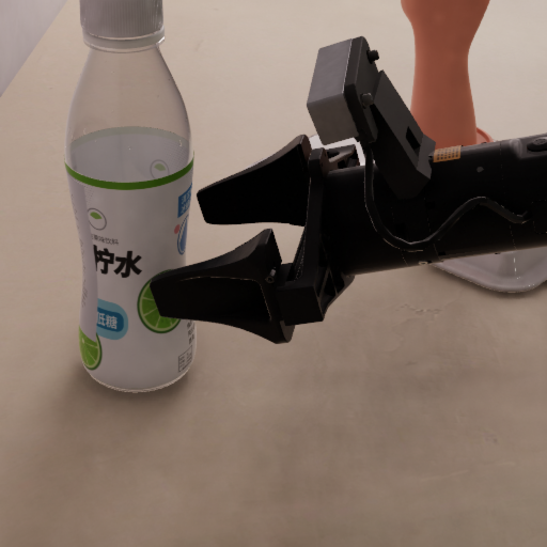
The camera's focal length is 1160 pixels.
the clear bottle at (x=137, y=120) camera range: 0.573 metres
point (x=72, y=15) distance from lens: 1.209 metres
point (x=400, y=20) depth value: 1.218 metres
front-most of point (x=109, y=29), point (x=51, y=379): Point (x=109, y=29)
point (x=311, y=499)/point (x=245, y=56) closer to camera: Point (x=311, y=499)
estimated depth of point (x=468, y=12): 0.798 metres
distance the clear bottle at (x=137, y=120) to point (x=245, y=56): 0.564 metres
